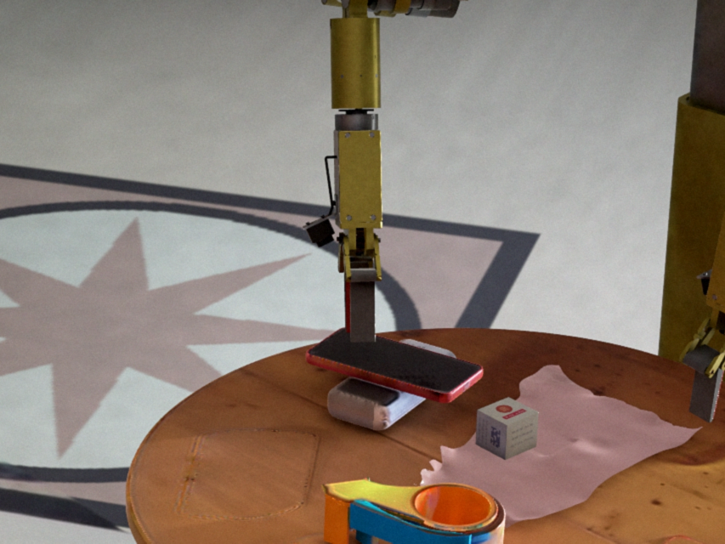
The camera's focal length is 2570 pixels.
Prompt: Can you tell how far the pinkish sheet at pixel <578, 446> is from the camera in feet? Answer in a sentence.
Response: From where the picture was taken, the pinkish sheet at pixel <578, 446> is about 8.1 ft away.

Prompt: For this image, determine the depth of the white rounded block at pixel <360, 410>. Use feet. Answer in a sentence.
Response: The range from the camera to the white rounded block at pixel <360, 410> is 8.2 ft.

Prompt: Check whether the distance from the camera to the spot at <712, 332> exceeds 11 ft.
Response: Nope.

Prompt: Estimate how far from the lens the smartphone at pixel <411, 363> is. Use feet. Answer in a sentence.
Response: The picture puts the smartphone at pixel <411, 363> at a depth of 8.4 ft.

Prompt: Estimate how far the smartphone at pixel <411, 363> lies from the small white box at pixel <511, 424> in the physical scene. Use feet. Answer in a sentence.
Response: The small white box at pixel <511, 424> and the smartphone at pixel <411, 363> are 0.5 ft apart.

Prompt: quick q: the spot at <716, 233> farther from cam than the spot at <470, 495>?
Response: Yep.

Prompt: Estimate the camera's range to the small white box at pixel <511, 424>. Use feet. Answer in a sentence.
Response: The camera is separated from the small white box at pixel <511, 424> by 8.0 ft.

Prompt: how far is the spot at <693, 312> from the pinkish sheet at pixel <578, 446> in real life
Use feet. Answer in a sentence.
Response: The Euclidean distance from the pinkish sheet at pixel <578, 446> to the spot at <693, 312> measures 1.0 ft.

